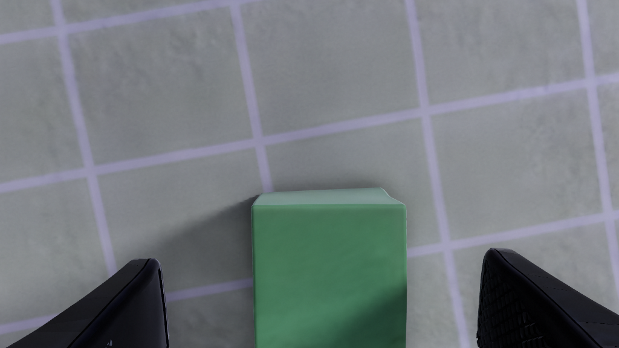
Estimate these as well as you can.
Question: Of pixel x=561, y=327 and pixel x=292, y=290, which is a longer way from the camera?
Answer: pixel x=292, y=290

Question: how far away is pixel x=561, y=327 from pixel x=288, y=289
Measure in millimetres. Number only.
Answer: 57

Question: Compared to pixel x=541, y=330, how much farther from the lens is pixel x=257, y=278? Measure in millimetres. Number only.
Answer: 32

